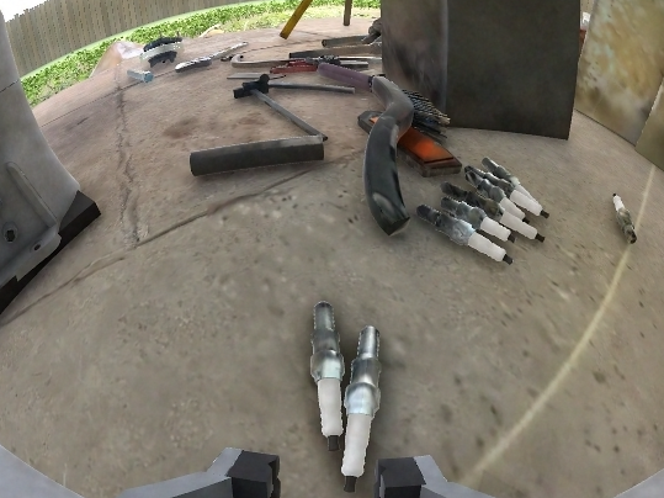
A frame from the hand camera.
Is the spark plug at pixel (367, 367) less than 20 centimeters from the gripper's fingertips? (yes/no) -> Yes
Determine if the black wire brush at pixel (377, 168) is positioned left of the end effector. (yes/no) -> No
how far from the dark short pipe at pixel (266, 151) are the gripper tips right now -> About 26.4 centimeters
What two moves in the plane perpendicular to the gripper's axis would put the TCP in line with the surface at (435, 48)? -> Right 12.1 centimeters, up 33.8 centimeters
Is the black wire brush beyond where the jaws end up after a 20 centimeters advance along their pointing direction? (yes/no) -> No
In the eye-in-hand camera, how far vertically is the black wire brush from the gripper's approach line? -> Up 14.8 centimeters
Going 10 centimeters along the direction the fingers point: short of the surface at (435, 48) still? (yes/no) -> Yes
